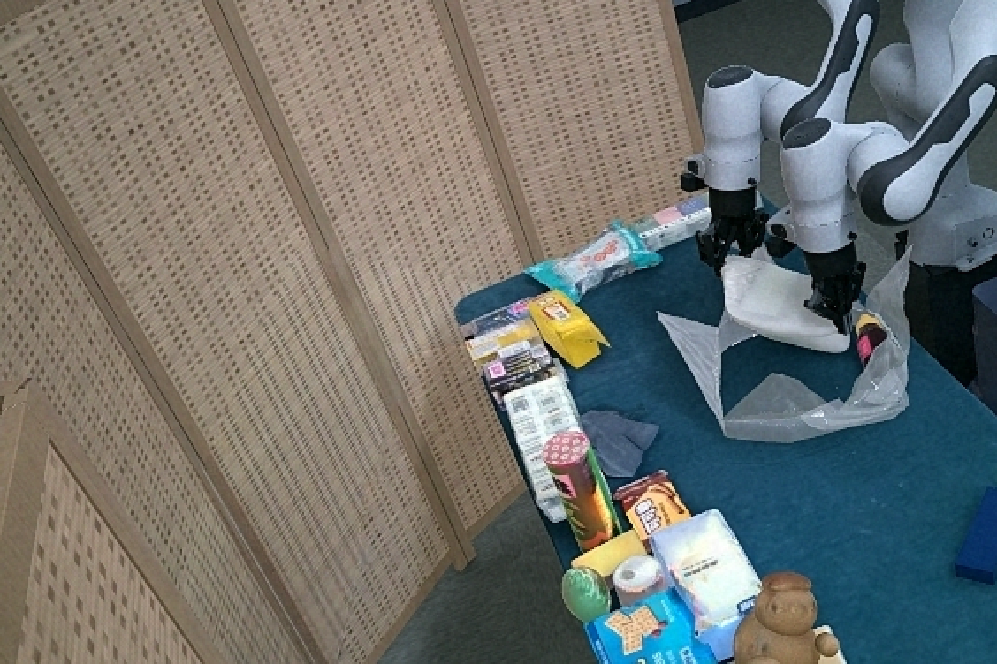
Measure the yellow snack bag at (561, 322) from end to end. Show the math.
Actual size ≈ 16.4 cm
Opposite edges: (540, 296), (592, 359)
Size in pixels = √((592 - 540)² + (359 - 296)²) = 82 px
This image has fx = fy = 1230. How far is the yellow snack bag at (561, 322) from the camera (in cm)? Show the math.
Distance = focal length · actual size / size in pixels = 1230 · 16.4 / 82 = 246.0 cm
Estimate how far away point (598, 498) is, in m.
1.839
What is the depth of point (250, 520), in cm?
249.4
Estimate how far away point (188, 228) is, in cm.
230.0
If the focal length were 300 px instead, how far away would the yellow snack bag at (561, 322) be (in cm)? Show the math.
Distance = focal length · actual size / size in pixels = 300 · 16.4 / 82 = 60.0 cm
